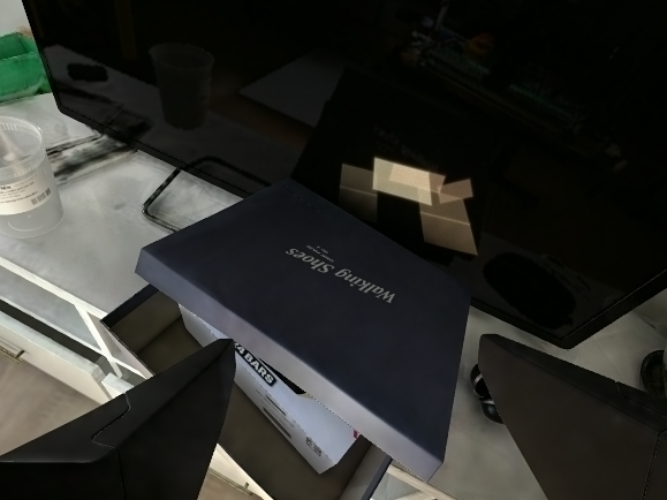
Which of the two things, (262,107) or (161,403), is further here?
(262,107)

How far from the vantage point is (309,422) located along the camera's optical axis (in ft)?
1.206

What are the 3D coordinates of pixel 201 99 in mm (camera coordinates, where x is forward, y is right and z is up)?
(522, -189, 215)

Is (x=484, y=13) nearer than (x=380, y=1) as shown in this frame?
Yes

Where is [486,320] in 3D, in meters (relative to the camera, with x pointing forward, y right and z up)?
(0.623, 0.257, -0.118)

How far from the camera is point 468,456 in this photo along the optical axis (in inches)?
18.94

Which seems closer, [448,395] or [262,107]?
[448,395]

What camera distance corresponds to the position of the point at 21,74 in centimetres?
68.2

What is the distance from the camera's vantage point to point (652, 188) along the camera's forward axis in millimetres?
383

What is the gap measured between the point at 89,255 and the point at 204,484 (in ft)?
2.195

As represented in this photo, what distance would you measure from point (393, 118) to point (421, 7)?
11.5cm

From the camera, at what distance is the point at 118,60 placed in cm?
53.1

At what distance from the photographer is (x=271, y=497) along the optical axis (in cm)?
31.5

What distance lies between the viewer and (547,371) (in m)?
0.079

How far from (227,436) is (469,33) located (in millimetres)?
504

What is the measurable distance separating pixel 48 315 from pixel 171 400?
77.6 cm

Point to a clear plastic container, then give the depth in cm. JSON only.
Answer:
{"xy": [2, 151], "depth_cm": 51.5}

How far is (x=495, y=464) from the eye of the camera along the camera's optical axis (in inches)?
18.99
